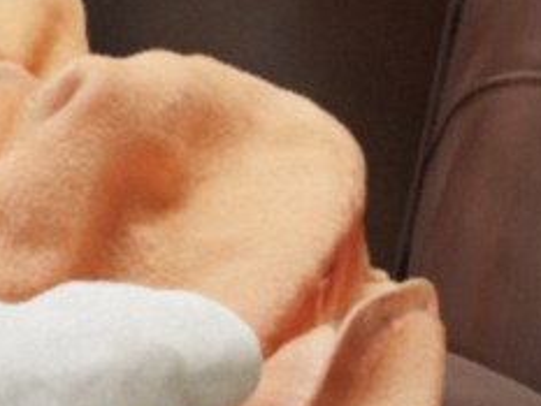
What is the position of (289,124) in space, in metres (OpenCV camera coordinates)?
(0.007, -0.029, 1.136)

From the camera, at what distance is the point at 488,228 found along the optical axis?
1236 mm

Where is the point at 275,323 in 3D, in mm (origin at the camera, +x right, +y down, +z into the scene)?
(2, 39, 999)

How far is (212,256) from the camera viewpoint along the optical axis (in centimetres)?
103.1

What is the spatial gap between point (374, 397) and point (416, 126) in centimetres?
47.5

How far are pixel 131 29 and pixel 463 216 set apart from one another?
25.3 centimetres

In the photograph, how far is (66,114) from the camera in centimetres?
101.0

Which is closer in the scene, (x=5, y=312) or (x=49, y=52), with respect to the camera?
(x=5, y=312)

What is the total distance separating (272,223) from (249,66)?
40.6 cm

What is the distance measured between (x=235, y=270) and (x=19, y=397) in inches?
6.61

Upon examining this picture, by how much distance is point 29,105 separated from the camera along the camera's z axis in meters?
1.041

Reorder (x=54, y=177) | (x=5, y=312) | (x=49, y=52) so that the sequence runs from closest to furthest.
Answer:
(x=5, y=312) < (x=54, y=177) < (x=49, y=52)

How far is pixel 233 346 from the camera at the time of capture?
93.1 cm

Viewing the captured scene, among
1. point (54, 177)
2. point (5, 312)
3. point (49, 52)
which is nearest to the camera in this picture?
point (5, 312)

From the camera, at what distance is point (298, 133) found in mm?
1132

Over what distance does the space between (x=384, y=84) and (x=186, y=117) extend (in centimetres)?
41.0

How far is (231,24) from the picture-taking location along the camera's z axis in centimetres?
145.2

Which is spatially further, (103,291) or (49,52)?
(49,52)

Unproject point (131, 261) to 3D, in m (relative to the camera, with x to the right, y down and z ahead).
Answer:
(-0.046, 0.019, 1.019)

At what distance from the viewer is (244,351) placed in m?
0.936

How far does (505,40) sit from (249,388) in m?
0.373

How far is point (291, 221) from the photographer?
1.053m

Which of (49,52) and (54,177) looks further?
(49,52)
